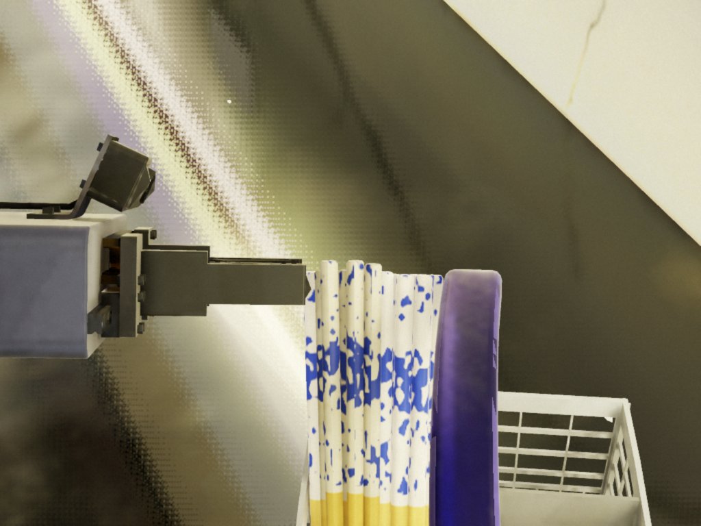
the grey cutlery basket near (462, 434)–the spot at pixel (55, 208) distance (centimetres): 20.0
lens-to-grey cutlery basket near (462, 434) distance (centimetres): 44.0
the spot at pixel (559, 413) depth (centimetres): 58.3
